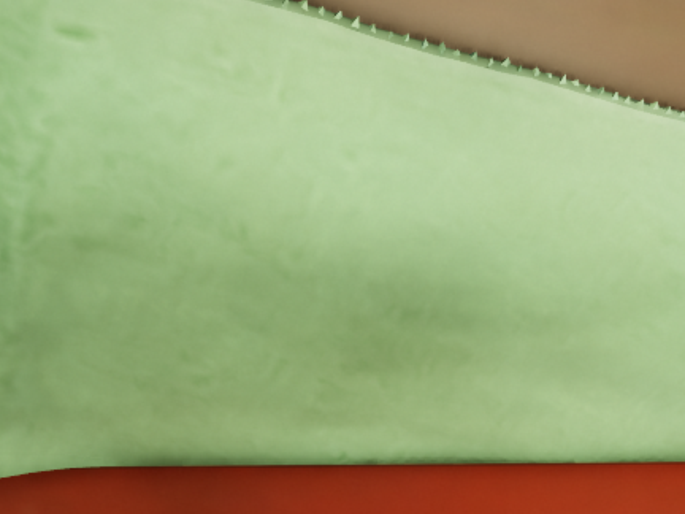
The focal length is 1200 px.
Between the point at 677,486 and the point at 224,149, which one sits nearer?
the point at 224,149

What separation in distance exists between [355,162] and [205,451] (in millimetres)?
54

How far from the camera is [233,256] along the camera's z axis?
12.7 centimetres

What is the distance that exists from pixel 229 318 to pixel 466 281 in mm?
27

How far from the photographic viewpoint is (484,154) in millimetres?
116

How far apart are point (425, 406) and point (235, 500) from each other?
0.090ft

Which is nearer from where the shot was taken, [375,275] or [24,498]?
[375,275]

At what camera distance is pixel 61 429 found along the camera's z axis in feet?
0.494

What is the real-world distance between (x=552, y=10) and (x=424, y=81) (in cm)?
1.3

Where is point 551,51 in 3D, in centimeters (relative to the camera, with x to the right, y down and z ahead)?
(1.9, -1.9, 11.0)

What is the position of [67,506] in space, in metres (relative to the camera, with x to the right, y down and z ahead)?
(-0.035, 0.032, 0.153)

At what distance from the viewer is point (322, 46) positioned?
0.352ft

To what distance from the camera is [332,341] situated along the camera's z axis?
13.7 centimetres

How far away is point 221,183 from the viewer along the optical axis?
0.391 feet

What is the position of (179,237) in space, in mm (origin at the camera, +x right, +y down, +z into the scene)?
(-17, -2, 125)

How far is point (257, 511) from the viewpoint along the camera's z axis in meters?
0.150

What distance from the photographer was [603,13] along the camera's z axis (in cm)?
10.6

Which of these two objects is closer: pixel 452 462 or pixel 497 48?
pixel 497 48

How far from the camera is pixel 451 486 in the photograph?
5.96 inches

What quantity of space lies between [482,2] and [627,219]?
3.0 cm

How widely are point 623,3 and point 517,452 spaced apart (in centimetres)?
6.7
